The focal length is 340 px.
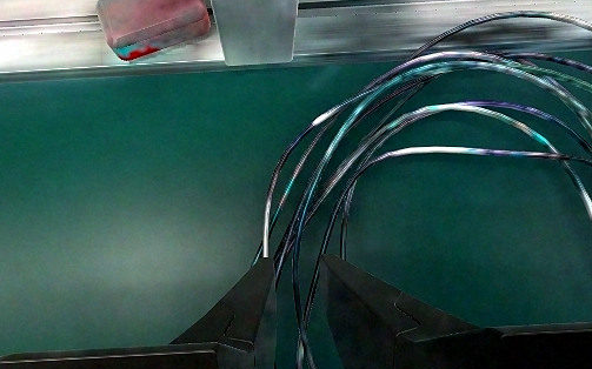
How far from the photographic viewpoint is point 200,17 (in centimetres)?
13.4

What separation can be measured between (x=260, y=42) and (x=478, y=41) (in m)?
0.09

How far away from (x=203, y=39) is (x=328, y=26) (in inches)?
2.07

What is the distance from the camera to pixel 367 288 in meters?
0.08

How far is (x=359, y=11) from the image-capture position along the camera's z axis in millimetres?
157

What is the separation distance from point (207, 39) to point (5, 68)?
0.279 ft

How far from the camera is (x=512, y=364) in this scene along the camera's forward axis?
38 mm

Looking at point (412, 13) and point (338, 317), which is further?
point (412, 13)

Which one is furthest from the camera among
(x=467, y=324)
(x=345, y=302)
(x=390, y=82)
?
(x=390, y=82)

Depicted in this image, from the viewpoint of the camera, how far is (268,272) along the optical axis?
92mm

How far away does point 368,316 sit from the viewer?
2.74 inches

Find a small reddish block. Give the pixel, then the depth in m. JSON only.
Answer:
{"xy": [180, 5], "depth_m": 0.132}

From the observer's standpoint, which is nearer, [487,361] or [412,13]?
[487,361]

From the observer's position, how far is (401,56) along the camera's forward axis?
15.5 cm

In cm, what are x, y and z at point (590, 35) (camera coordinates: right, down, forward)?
(11.7, -6.0, 15.7)

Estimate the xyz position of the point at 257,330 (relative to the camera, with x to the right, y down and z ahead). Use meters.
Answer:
(-0.008, 0.027, 0.061)

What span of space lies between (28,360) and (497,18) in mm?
179

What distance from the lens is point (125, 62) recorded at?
0.14 m
